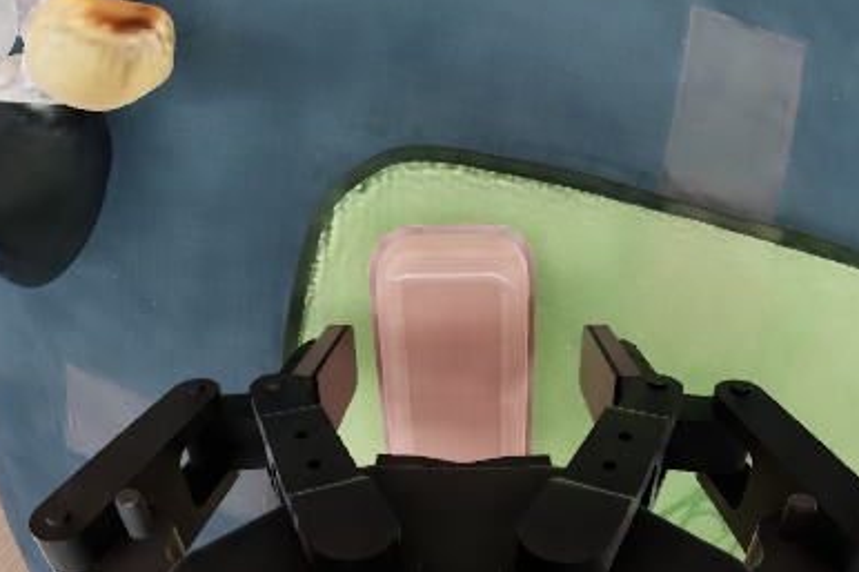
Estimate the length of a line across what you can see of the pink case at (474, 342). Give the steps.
True size ≈ 5.2 cm
Endpoints: (373, 342), (533, 342)
Size in the image = 533 − 373 = 160 px
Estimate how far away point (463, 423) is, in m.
0.145
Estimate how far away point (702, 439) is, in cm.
9.6
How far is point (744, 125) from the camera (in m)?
0.162
